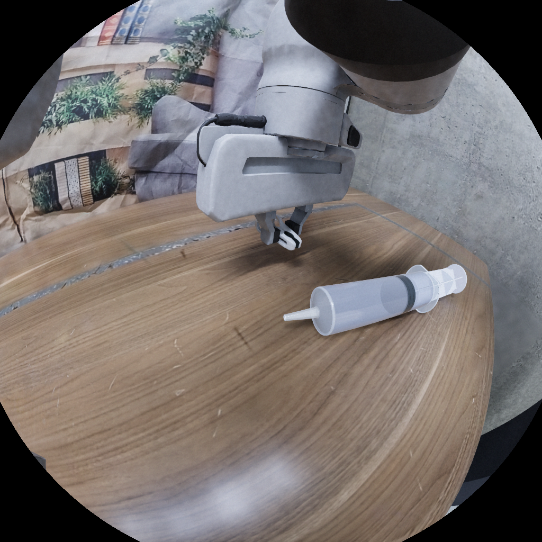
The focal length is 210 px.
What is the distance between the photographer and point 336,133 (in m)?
0.155

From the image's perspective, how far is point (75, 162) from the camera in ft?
0.852

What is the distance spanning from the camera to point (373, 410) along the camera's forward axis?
0.131m

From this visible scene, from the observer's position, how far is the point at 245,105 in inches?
17.57

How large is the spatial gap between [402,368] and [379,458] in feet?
0.310

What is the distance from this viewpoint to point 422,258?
0.361 metres

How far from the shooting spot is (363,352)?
0.180 metres

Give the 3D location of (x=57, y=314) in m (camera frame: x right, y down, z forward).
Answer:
(-0.261, 0.053, 0.153)

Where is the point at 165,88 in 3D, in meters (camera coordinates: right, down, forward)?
(-0.232, -0.402, 0.286)

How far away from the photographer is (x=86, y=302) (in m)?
0.178

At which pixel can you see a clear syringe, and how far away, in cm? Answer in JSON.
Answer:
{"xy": [343, 308], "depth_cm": 16.8}

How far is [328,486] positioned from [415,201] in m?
0.831

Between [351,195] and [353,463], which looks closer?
[353,463]

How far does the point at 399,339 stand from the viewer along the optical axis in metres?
0.194

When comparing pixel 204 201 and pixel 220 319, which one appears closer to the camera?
pixel 204 201

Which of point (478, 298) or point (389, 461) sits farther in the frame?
point (478, 298)

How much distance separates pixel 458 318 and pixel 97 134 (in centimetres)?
75.3

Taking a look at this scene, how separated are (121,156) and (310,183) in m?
0.423

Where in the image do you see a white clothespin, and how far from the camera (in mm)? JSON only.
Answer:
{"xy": [292, 239], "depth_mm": 235}
